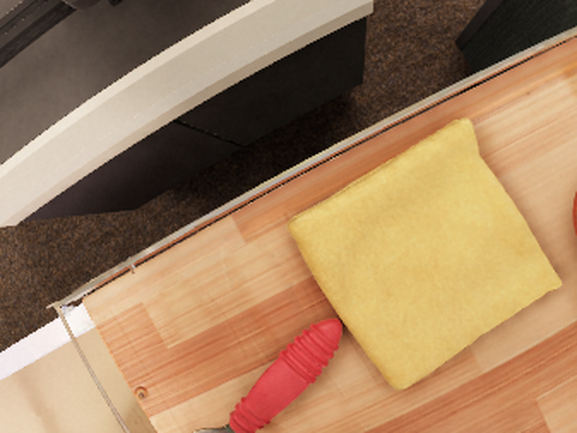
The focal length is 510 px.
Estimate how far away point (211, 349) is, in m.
0.259
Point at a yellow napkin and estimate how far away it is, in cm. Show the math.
Position in the image: (437, 242)
Edges: (335, 310), (514, 203)
Apparent size = √((514 - 335)² + (310 - 203)²) = 209 px
Actual size ≈ 10.2 cm
Distance = focal length × actual size / apparent size = 510 × 10.2 / 209 = 24.9 cm
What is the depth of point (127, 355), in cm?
26.0
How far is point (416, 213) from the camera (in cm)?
24.4
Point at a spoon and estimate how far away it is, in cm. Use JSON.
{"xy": [266, 399], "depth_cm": 24.5}
